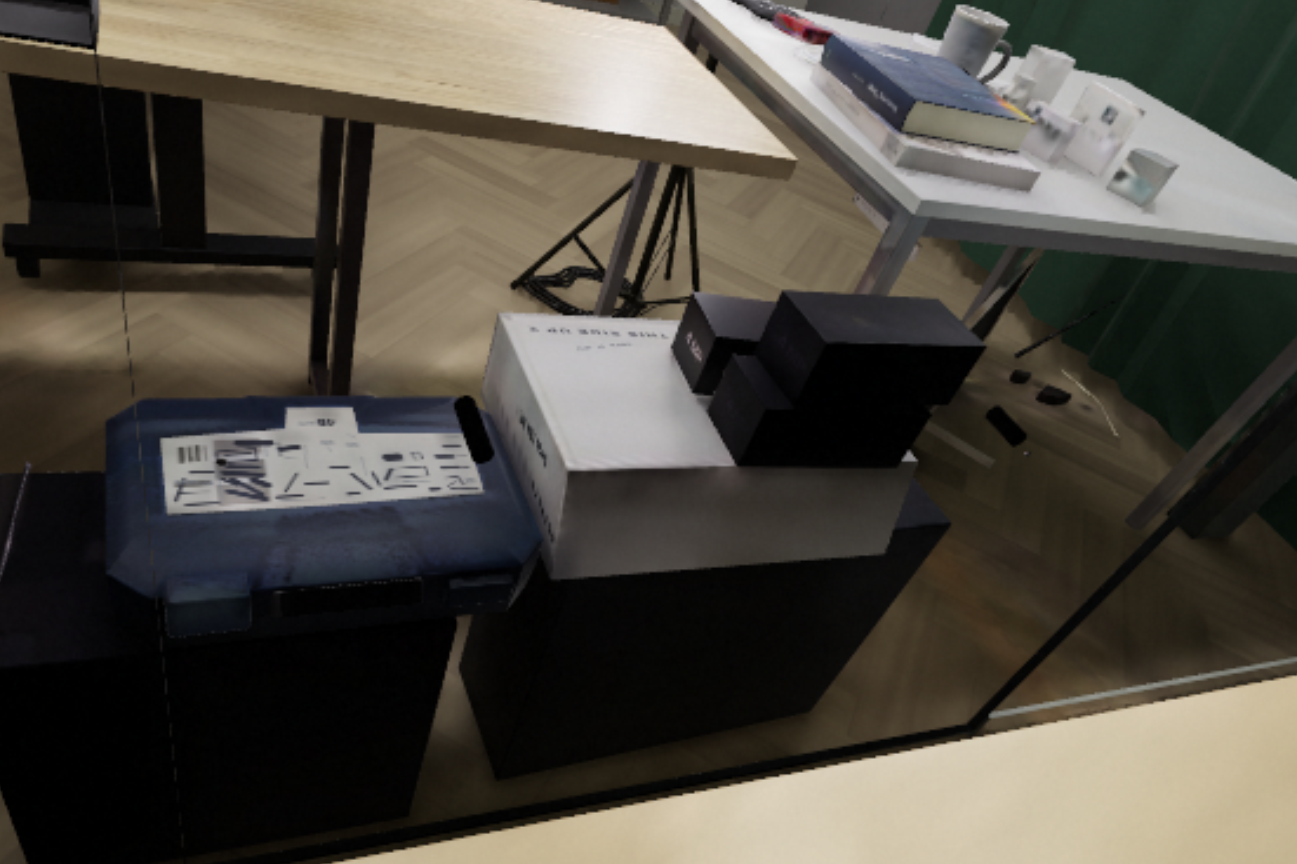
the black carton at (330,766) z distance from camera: 38.7 inches.
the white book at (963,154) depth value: 46.9 inches.
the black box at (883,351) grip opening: 4.5 inches.
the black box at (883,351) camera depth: 33.5 inches.
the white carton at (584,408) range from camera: 35.7 inches.
